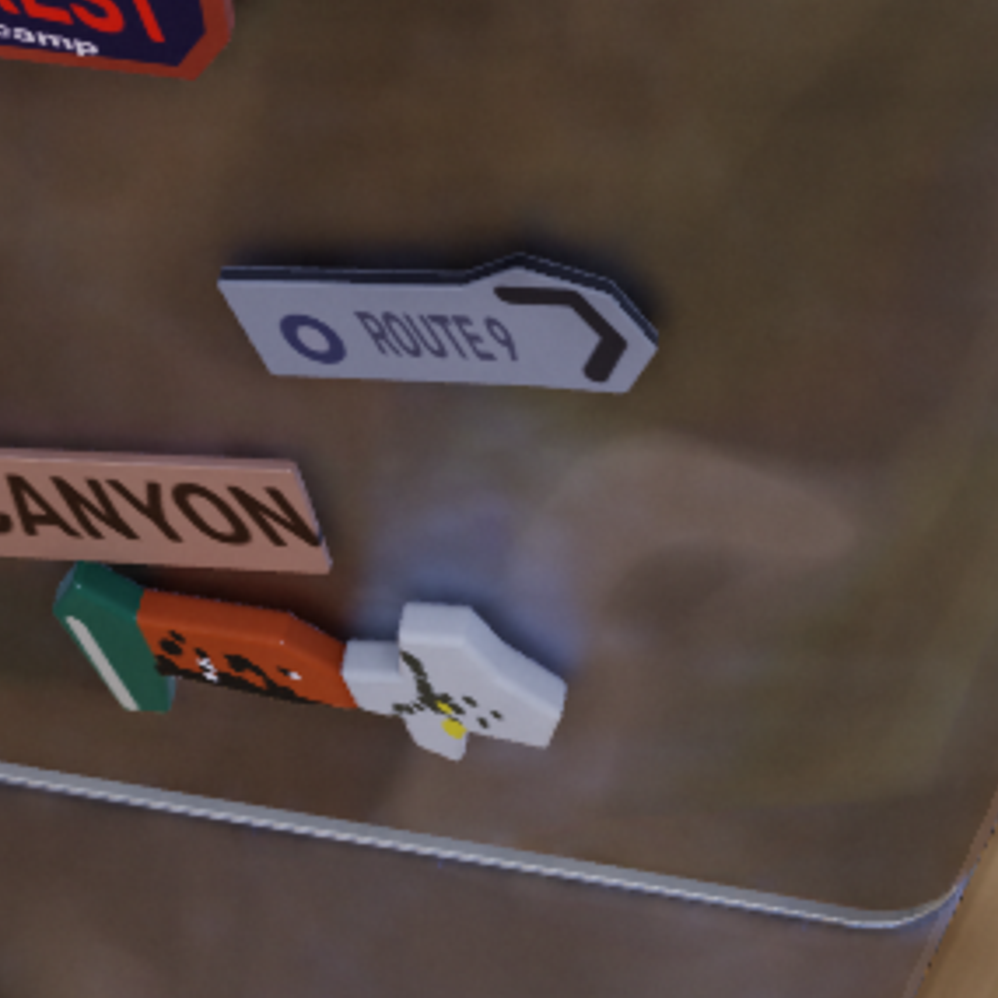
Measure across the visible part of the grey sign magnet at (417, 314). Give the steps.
True size: about 7.7 cm
Edges: (231, 305), (651, 326)
Size in pixels = sqrt((651 - 231)^2 + (326 - 305)^2) = 421 px
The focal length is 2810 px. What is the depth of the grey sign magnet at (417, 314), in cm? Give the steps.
Distance = focal length * true size / size in pixels = 2810 * 7.7 / 421 = 51.4 cm
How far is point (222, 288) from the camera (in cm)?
51.0
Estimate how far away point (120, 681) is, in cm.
64.0
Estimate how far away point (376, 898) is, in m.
0.749
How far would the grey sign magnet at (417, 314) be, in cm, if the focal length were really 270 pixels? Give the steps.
Distance = focal length * true size / size in pixels = 270 * 7.7 / 421 = 4.9 cm
